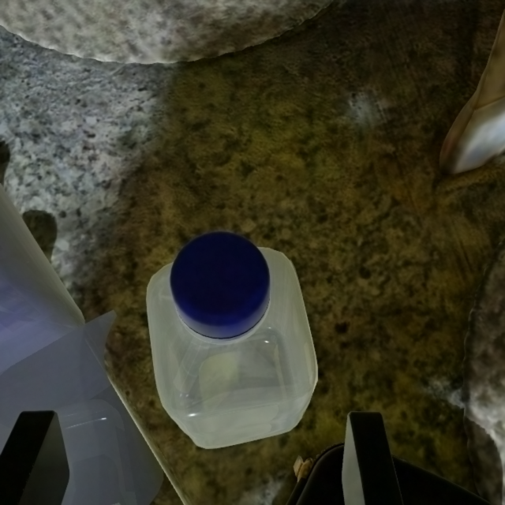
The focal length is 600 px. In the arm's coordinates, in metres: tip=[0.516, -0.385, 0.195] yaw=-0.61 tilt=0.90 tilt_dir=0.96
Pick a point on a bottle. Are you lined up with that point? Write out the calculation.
Bottle: at (219, 374)
Where the gripper would land, going straight down: (231, 475)
Gap right in the image ≈ 0.000 m
Gap up in the image ≈ 0.024 m
Image right, in the arm's axes = (cos(yaw), sin(yaw)) = (cos(-0.61), sin(-0.61)) = (0.820, -0.573)
Image up, in the arm's axes = (-sin(yaw), cos(yaw)) = (0.573, 0.820)
Move = gap right · image right + gap up · image up = 0.000 · (0.820, -0.573) + 0.024 · (0.573, 0.820) = (0.014, 0.020) m
New position = tip + move = (0.516, -0.385) + (0.014, 0.020) = (0.530, -0.365) m
Distance to move = √(0.014² + 0.020²) = 0.024 m
Lined up (within 0.02 m)? 0.024 ≥ 0.02, so no
